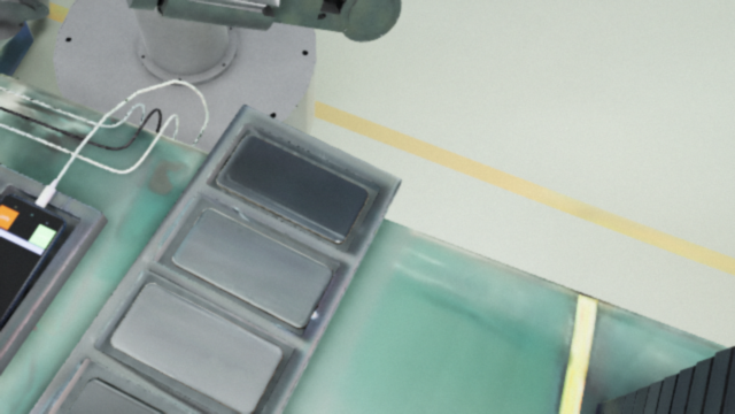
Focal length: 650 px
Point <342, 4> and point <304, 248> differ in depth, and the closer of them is point <342, 4>.
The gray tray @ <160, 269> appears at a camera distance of 66.2 centimeters.
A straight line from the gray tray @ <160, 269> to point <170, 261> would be 2.2 centimeters long.
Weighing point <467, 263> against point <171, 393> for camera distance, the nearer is point <171, 393>.
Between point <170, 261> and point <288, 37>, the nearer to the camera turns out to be point <170, 261>.
